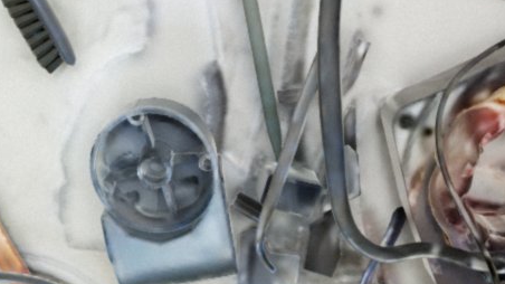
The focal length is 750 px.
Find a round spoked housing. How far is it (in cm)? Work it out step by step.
Location: (162, 183)
Endpoints: (111, 265), (225, 184)
Apparent span = √((225 − 111)² + (265 − 184)²) = 140 px
Physical span ≈ 4.9 cm
Depth = focal length × physical span / apparent span = 750 × 4.9 / 140 = 26.3 cm
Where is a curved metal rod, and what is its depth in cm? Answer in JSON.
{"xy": [359, 45], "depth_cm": 25.3}
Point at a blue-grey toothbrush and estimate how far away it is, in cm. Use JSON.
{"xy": [44, 20], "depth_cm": 23.6}
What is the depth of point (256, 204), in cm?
27.1
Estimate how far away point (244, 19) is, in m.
0.25
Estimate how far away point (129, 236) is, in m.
0.25
